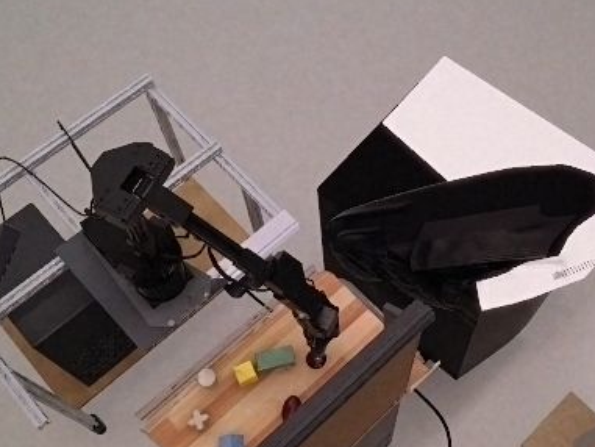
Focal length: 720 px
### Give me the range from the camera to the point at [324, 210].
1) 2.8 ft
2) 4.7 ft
2) 4.7 ft

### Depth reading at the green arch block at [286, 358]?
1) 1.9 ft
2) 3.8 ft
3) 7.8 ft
2) 3.8 ft

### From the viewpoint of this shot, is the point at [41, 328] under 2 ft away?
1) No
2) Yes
1) No

